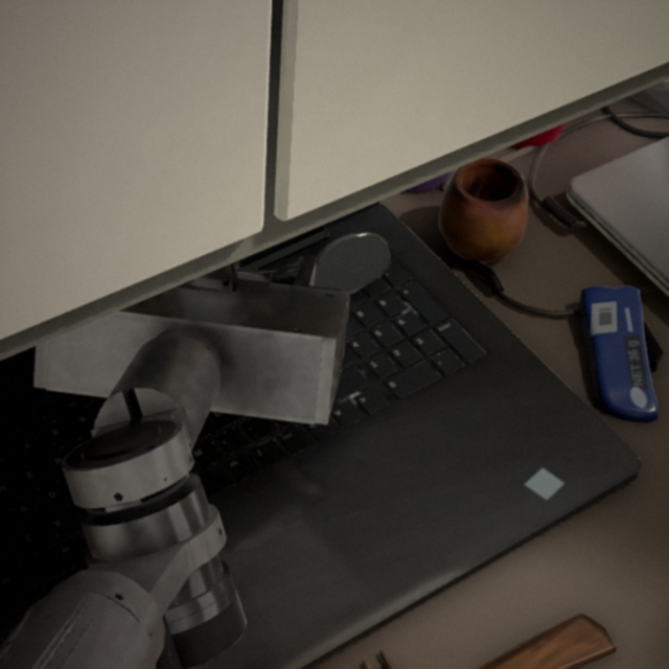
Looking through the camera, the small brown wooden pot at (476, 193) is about 45.4 inches away.
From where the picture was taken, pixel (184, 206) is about 20.9 inches away.
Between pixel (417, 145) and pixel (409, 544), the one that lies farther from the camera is pixel (409, 544).
